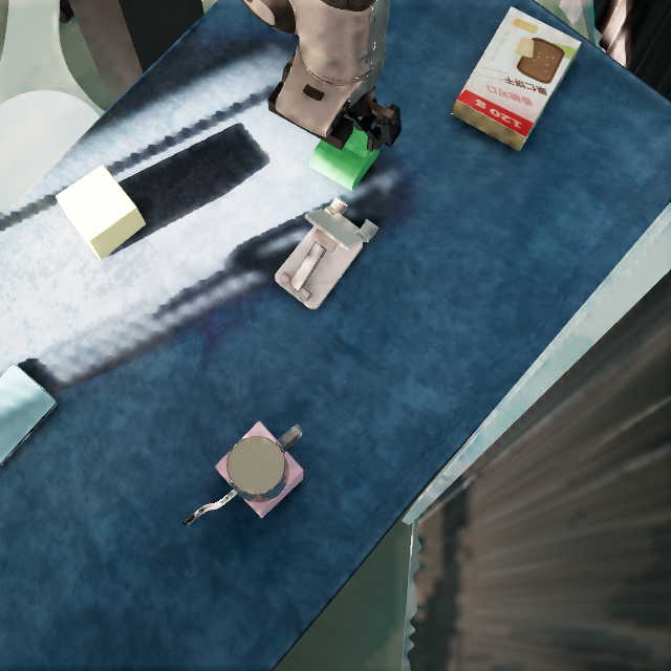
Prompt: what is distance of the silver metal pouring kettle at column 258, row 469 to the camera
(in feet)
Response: 3.9

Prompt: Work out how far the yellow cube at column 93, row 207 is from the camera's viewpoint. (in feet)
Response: 4.4

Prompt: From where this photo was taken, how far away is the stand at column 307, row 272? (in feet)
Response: 4.5

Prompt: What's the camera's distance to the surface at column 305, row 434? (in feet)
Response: 4.5

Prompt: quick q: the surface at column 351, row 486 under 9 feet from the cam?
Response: yes

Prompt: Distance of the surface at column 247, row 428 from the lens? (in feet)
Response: 4.5

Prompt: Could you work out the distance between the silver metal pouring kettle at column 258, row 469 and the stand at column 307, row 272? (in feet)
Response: 0.9

